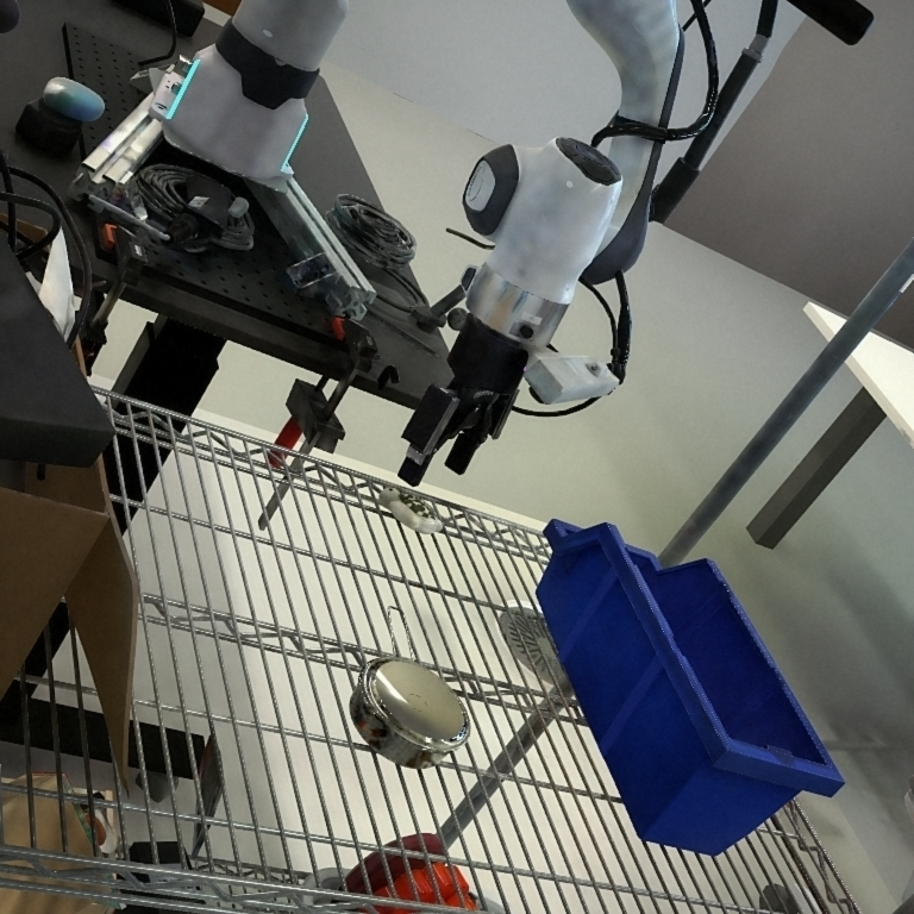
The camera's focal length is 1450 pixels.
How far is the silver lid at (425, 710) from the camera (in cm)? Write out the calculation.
Actual span ≈ 9.8 cm
Opposite edges: (367, 664), (465, 742)
Span in the image = √((465 − 367)² + (742 − 664)²) = 125 px
Depth = focal length × actual span ÷ span in the image = 1450 × 9.8 ÷ 125 = 113.7 cm
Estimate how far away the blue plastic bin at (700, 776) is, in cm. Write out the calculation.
Actual span ≈ 30.7 cm
Opposite edges: (595, 525), (753, 831)
Span in the image = √((753 − 595)² + (831 − 525)²) = 344 px
Depth = focal length × actual span ÷ span in the image = 1450 × 30.7 ÷ 344 = 129.4 cm
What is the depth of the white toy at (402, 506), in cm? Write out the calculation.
Actual span ≈ 7.1 cm
Opposite edges: (379, 492), (440, 529)
Span in the image = √((440 − 379)² + (529 − 492)²) = 71 px
Depth = focal length × actual span ÷ span in the image = 1450 × 7.1 ÷ 71 = 145.0 cm
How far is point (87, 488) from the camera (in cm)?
83.1
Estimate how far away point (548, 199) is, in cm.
128.8
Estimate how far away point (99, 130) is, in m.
1.67
